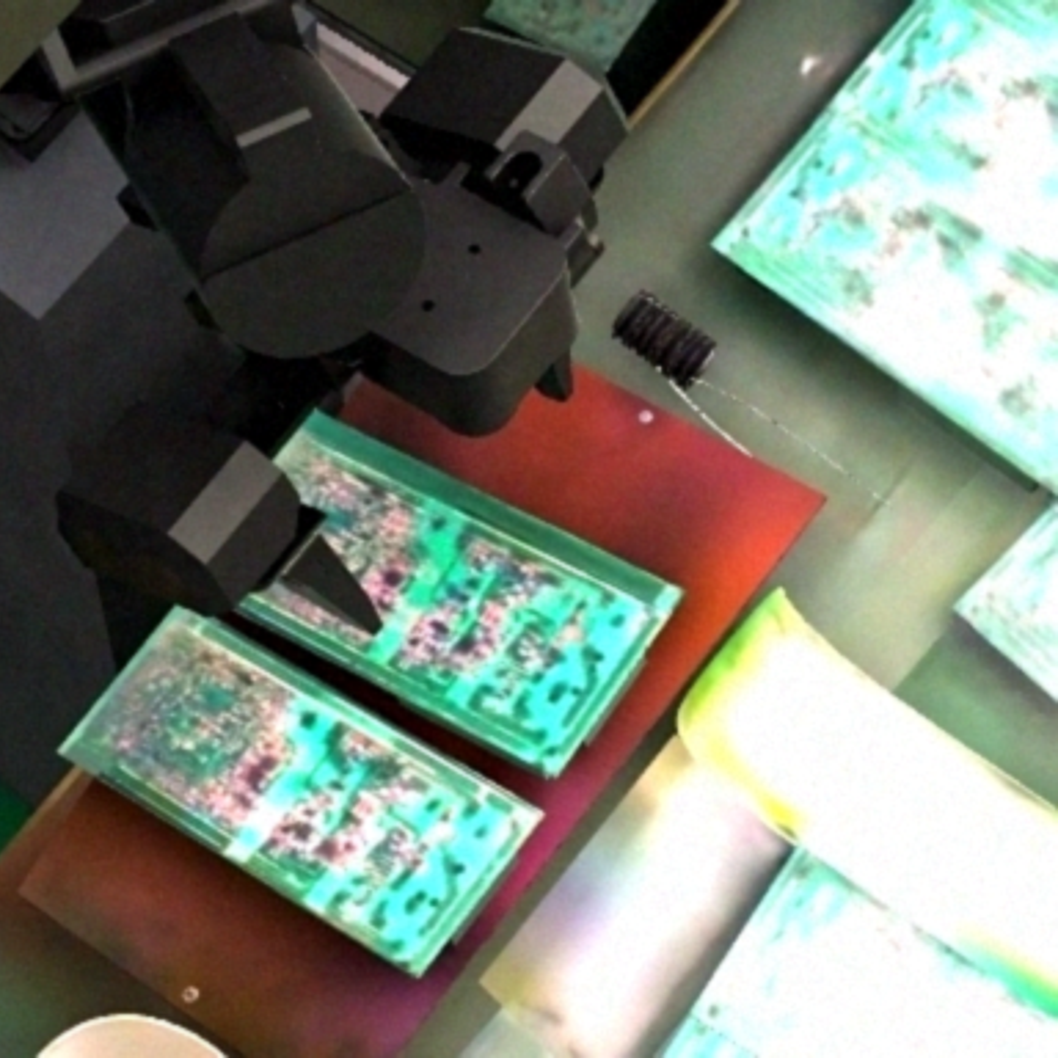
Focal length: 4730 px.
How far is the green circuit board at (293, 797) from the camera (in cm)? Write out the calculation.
Real size ≈ 6.2 cm
Endpoints: (248, 870), (354, 700)
Apparent size = √((354 - 248)² + (870 - 700)²) = 200 px
Distance from the camera = focal length × real size / apparent size = 4730 × 6.2 / 200 = 146.6 cm
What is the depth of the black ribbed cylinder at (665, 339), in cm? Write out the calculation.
Real size ≈ 3.2 cm
Endpoints: (624, 308), (704, 369)
Apparent size = √((704 - 624)² + (369 - 308)²) = 101 px
Distance from the camera = focal length × real size / apparent size = 4730 × 3.2 / 101 = 149.9 cm
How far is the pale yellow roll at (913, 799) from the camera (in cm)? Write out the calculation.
Real size ≈ 5.3 cm
Endpoints: (851, 878), (959, 744)
Apparent size = √((959 - 851)² + (878 - 744)²) = 172 px
Distance from the camera = focal length × real size / apparent size = 4730 × 5.3 / 172 = 145.8 cm
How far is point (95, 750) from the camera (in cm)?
143.0
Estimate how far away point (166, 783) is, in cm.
141.8
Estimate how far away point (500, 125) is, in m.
1.271
